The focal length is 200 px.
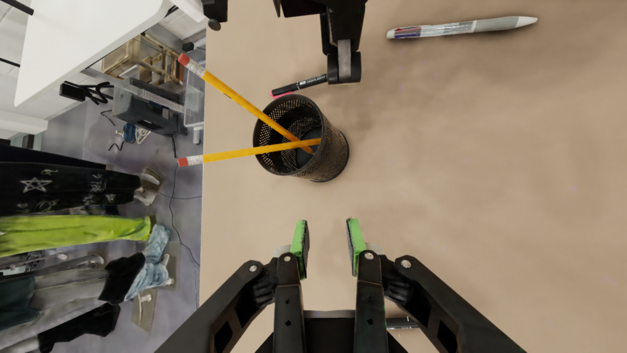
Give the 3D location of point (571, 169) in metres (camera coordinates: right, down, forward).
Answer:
(0.238, -0.007, 0.181)

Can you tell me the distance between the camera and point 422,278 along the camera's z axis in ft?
0.308

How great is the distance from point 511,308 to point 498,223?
0.260 ft

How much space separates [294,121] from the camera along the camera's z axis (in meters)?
0.251

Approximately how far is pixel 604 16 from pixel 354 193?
11.25 inches

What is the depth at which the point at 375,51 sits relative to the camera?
26.6cm

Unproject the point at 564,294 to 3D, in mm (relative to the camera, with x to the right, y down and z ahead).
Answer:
(225, 106, 176)

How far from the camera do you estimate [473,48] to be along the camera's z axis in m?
0.221

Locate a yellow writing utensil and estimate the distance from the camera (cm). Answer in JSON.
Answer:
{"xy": [243, 102], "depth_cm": 18.1}

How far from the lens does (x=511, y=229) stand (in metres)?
0.194

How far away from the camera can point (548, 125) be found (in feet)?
0.624

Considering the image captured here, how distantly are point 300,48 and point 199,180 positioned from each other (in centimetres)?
169.9

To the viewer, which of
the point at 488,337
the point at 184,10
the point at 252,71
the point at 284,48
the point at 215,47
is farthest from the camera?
the point at 215,47

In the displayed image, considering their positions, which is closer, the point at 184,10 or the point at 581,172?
the point at 184,10

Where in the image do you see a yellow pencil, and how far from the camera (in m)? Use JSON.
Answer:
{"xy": [216, 155], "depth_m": 0.177}

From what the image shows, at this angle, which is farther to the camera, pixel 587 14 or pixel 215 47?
pixel 215 47

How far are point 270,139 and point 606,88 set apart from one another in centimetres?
32.4

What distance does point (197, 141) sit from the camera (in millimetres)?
1698

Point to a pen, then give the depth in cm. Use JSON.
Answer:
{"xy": [463, 25], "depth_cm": 21.8}

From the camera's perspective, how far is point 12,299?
1.055 m
